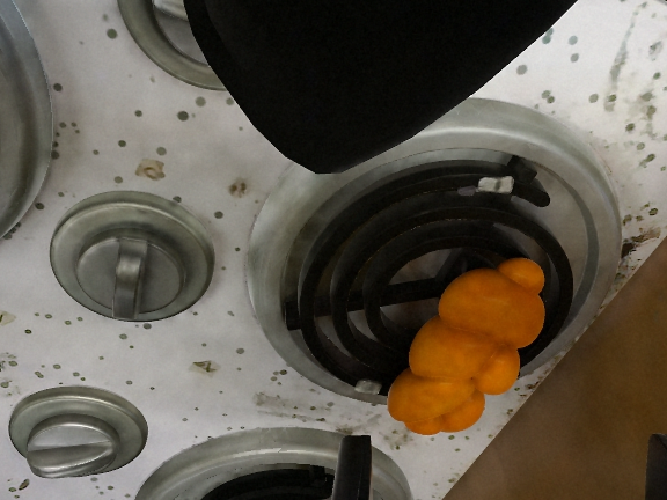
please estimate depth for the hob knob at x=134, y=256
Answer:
212 millimeters
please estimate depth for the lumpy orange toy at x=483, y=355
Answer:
219 millimeters
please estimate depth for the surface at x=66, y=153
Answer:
208 millimeters
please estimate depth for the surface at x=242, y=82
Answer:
32 millimeters
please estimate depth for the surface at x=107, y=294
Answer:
228 millimeters
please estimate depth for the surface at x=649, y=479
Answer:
152 millimeters
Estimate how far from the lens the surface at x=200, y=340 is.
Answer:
259 millimeters
